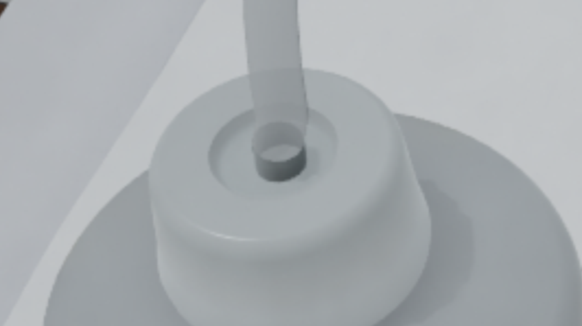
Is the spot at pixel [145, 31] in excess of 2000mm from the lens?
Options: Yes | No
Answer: No
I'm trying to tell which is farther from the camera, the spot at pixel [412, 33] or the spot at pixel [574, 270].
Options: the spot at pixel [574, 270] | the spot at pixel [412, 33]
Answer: the spot at pixel [412, 33]
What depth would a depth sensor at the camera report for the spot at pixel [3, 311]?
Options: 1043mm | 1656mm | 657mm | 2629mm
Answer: 657mm
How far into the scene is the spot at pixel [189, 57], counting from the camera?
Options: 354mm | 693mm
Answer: 693mm
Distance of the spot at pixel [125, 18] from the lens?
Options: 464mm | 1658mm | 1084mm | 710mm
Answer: 710mm
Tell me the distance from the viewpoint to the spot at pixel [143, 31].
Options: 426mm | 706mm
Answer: 706mm
